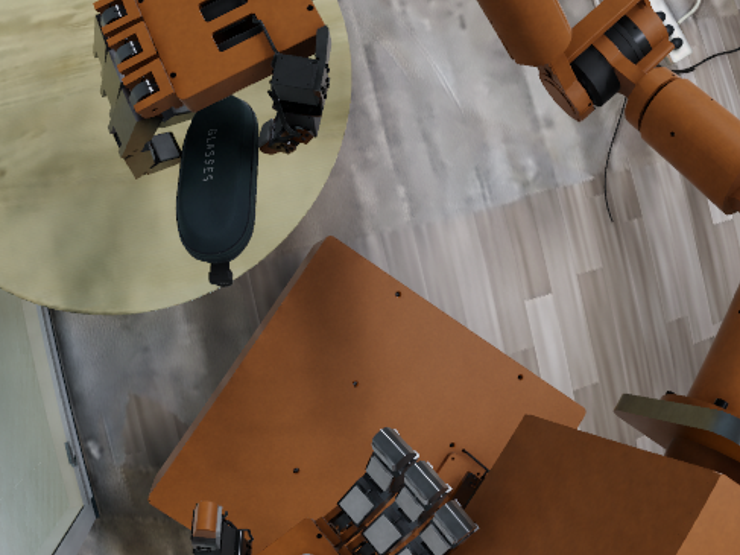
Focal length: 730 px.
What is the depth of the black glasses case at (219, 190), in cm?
63.8
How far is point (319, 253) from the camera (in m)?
1.276
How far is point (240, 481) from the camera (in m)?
1.198
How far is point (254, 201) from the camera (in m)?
0.627
